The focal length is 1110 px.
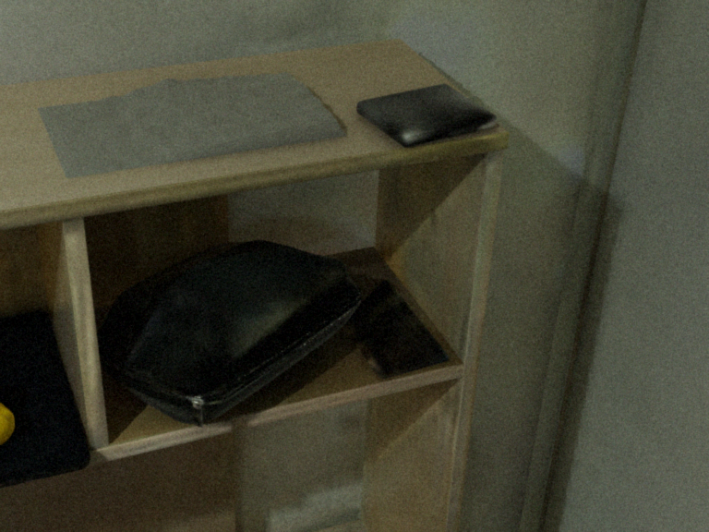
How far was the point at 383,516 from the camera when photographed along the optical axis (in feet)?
5.025

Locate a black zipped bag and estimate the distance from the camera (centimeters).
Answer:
[230, 316], 106.0 centimeters

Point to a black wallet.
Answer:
(399, 110)

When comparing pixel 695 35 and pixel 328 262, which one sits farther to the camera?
pixel 695 35

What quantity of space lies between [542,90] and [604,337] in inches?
15.63

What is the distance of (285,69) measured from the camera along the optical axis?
3.773 feet

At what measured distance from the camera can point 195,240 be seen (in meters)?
1.250

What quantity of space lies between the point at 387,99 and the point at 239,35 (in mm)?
226

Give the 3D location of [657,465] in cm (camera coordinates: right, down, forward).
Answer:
(41.7, 27.4, 153.0)

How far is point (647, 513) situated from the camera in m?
1.575

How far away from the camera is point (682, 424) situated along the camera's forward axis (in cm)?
146.0

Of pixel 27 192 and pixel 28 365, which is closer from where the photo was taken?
pixel 27 192

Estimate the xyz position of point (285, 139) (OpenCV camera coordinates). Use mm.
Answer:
(-62, -114, 1005)

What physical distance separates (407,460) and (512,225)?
34.8cm

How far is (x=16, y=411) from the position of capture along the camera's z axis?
1079 mm

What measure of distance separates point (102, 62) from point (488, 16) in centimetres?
45.5

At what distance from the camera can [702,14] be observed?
50.54 inches

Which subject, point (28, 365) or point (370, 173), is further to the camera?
point (370, 173)

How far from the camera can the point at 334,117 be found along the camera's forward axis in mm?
1059
